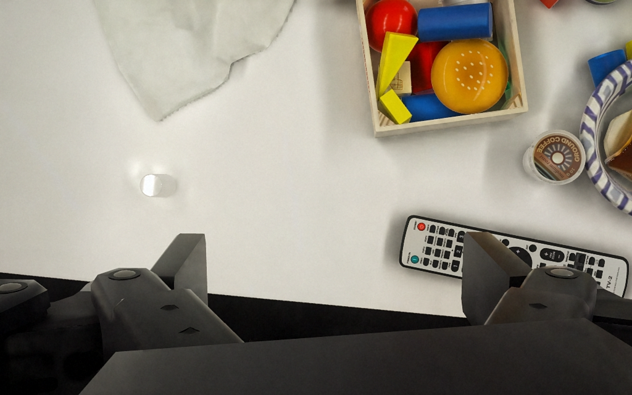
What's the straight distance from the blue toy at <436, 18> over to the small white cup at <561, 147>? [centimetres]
15.6 cm

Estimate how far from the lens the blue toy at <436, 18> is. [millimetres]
532 mm

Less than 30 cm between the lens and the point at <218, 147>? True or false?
False

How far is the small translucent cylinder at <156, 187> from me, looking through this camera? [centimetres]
57.7 cm

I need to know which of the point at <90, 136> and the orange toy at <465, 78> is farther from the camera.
The point at <90, 136>

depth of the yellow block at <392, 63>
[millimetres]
533 mm

